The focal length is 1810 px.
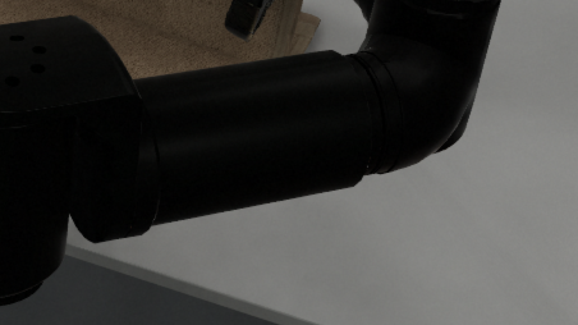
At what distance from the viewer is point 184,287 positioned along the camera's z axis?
1.584 meters

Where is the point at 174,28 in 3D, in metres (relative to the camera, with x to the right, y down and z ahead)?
(-0.107, -0.125, 1.686)

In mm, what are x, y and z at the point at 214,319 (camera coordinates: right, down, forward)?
(-102, 213, 2480)

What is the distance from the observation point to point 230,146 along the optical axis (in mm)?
1018

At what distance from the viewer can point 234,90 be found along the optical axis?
103.0 cm

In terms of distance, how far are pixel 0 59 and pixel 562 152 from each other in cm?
81.2

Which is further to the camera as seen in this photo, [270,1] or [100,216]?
[270,1]

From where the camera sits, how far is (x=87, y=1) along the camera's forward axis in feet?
5.649

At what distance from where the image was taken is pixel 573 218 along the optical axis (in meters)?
1.613

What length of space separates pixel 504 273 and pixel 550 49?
26.6 centimetres

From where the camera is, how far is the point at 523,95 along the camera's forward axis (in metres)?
1.700

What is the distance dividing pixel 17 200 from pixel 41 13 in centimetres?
78.3

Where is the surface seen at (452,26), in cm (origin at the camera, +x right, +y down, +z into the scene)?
(9.9, -8.3, 109.4)

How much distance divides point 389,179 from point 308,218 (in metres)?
0.085

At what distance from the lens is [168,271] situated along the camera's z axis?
1583 millimetres

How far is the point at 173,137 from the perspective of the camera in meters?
1.003

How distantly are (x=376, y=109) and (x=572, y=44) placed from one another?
0.715 meters

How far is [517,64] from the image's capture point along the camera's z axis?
172.3cm

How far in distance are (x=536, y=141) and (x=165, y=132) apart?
28.67 inches
